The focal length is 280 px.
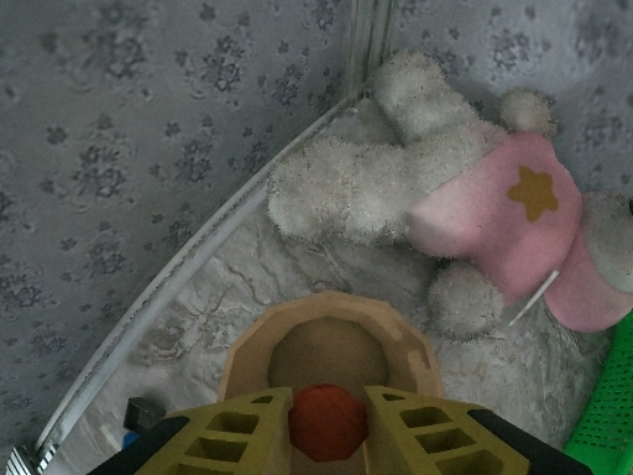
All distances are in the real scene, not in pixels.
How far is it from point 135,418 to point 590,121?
0.49 metres

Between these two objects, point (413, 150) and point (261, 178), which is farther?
point (261, 178)

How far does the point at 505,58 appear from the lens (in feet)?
0.62

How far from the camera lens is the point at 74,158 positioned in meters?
0.12

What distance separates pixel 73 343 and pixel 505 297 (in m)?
0.39

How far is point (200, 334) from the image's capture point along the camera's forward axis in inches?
8.00

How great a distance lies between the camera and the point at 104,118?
125 millimetres

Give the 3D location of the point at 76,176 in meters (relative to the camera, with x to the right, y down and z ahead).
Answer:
(-0.152, -0.039, 0.130)

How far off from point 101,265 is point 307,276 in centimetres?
18.0

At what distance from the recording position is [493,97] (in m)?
0.23

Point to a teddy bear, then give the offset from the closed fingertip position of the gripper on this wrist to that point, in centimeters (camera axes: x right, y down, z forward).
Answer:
(513,228), offset (11.7, -5.7, 6.0)

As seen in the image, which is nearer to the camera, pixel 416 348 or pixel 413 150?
pixel 416 348

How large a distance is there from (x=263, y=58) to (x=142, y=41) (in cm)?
10.8

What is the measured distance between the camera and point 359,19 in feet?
0.71

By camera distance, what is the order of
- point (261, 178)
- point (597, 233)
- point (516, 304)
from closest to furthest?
point (597, 233) < point (516, 304) < point (261, 178)

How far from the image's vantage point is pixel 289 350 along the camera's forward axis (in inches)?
7.61

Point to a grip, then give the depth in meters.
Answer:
(344, 426), 0.062 meters

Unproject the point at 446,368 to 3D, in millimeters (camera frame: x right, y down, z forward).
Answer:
(103, 103, 190)

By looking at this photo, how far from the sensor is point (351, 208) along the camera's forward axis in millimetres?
173
